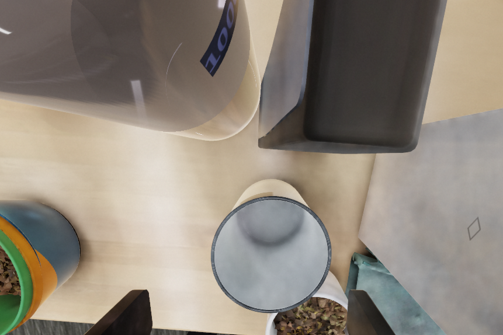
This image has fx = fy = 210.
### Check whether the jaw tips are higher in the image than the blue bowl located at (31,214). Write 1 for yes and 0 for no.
0.

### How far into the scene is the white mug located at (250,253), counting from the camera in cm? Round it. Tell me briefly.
20 centimetres.

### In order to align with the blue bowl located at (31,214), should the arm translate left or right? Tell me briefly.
Confirmed: left.

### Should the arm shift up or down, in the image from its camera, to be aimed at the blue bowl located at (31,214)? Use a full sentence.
It has to go up to point at the blue bowl located at (31,214).

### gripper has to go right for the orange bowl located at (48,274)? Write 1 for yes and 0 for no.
0

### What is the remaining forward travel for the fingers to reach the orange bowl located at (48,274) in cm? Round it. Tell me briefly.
7 centimetres forward.

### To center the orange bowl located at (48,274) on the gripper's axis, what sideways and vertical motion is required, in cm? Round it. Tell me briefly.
Move the gripper 19 centimetres left and 4 centimetres down.

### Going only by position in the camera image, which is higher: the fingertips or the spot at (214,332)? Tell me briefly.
In the camera image, the fingertips appear higher than the spot at (214,332).

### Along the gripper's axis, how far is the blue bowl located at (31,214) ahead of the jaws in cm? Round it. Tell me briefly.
9 centimetres forward.

